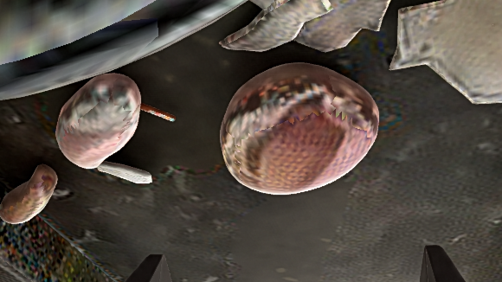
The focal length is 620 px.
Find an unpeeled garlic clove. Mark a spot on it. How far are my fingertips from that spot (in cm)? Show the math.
Where the fingertips would meet: pixel (294, 267), depth ≈ 12.7 cm
Unpeeled garlic clove: pixel (105, 124), depth ≈ 14.2 cm
Forward = object depth - fingertip depth = 14.2 - 12.7 = 1.5 cm
Right of the fingertips ≈ -4.4 cm
Down from the fingertips ≈ -3.0 cm
Straight-line distance = √(forward² + right² + down²) = √(1.5² + (-4.4)² + (-3.0)²) = 5.5 cm
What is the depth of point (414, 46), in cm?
13.3
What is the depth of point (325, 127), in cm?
13.3
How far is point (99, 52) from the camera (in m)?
0.029
